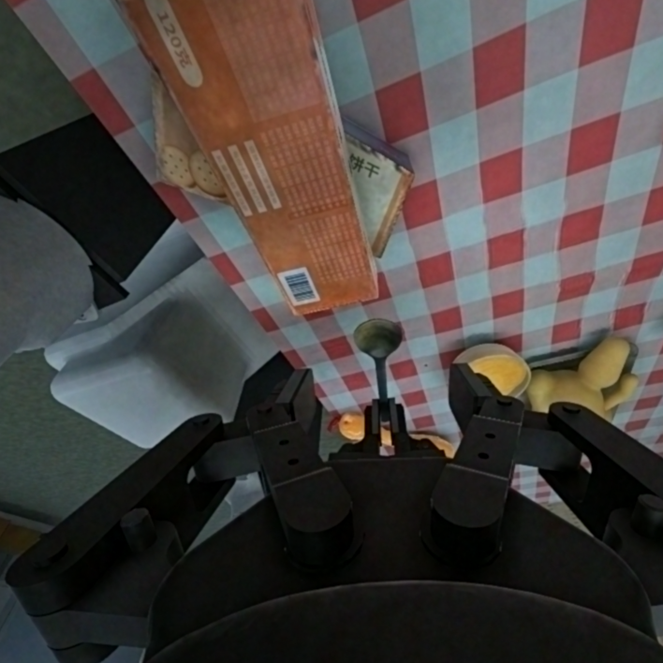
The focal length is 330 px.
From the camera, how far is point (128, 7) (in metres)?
0.215

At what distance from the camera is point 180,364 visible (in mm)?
561

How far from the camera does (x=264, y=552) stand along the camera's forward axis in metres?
0.058

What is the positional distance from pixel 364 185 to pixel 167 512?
286mm

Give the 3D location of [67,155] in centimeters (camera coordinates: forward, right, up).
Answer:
(44.6, -28.7, 18.8)

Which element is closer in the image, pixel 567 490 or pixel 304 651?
pixel 304 651

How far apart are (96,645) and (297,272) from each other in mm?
270

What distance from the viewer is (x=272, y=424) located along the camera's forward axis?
0.332ft

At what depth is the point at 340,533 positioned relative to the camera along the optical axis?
0.053 meters

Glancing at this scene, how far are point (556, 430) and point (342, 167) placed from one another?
0.223 metres

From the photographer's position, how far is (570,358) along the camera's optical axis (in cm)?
45.4

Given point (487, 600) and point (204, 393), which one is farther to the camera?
point (204, 393)

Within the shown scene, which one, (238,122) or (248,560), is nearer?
(248,560)

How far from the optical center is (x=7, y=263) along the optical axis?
357mm

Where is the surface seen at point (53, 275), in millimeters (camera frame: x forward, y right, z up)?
(391, -277, 49)

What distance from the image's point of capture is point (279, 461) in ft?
0.245
